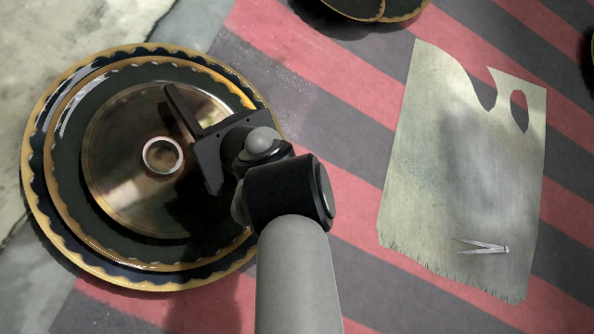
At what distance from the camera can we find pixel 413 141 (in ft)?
2.735

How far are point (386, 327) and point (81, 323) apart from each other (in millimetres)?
429

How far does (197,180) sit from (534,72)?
82.1 cm

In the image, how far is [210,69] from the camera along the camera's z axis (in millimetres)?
679

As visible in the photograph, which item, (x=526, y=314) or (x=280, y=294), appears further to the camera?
(x=526, y=314)

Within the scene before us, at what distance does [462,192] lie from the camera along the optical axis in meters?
0.847

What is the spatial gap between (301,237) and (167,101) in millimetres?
391

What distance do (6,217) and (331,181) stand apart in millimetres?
448

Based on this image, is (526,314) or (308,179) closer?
(308,179)

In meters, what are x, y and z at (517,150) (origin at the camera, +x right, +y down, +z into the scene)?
(0.451, -0.033, 0.944)

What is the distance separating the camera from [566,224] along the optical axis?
3.089 ft

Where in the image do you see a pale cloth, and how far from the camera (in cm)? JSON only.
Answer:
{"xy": [484, 194], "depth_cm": 86.9}

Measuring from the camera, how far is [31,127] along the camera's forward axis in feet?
1.836

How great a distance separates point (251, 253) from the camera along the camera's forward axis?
24.57 inches

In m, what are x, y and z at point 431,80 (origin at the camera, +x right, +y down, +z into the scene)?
(0.261, -0.169, 0.898)

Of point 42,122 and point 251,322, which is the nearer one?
point 42,122

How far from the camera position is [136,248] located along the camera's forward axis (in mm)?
579

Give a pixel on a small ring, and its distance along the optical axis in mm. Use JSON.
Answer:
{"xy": [177, 148], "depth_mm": 617}

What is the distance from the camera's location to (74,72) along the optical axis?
60.1cm
